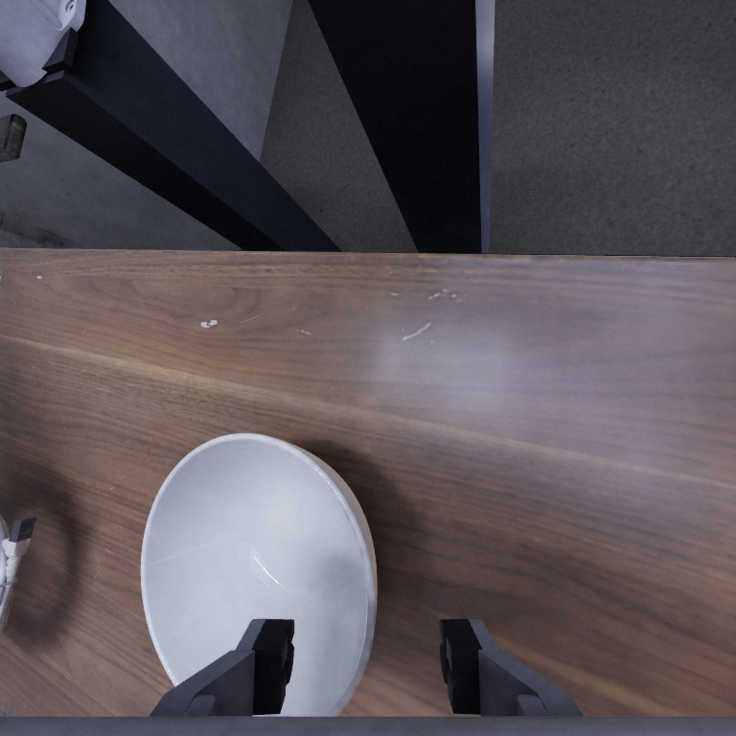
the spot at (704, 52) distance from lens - 903 mm
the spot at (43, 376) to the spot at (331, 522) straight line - 367 mm
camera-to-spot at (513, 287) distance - 191 mm
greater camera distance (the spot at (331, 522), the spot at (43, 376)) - the spot at (43, 376)
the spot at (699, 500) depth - 152 mm
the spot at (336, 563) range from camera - 201 mm
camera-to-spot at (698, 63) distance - 906 mm
